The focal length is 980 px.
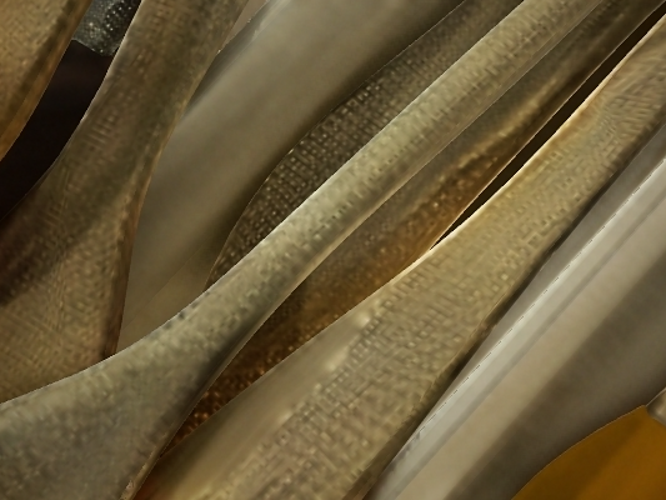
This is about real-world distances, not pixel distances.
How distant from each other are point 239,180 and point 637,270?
0.332 feet

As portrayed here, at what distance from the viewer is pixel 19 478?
0.640 ft

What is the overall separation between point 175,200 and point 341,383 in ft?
0.223

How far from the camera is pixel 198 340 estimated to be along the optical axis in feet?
0.655

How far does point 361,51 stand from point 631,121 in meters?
0.075

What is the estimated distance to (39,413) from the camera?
196 mm

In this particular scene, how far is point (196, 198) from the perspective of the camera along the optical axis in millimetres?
245

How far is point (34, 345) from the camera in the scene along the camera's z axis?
0.207m

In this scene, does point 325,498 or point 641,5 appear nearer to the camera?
point 325,498

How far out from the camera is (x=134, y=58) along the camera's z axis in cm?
21.8

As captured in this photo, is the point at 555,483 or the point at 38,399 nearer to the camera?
the point at 38,399

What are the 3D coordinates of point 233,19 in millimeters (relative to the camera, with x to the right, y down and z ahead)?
(-22, -51, 219)

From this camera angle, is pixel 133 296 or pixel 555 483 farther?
pixel 133 296

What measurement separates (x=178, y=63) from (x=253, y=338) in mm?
68

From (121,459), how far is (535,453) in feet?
0.319

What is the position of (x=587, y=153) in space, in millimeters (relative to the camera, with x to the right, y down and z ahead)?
(55, -21, 213)

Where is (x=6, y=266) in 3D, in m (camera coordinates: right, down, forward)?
(-0.070, 0.004, 0.213)

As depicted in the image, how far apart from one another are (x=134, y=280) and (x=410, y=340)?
82 millimetres

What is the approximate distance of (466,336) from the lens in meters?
0.199

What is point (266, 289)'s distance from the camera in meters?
0.202

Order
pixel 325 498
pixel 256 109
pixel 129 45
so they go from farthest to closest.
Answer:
pixel 256 109 → pixel 129 45 → pixel 325 498

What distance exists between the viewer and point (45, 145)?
0.823 feet

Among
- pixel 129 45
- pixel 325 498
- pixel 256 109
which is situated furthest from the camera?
pixel 256 109
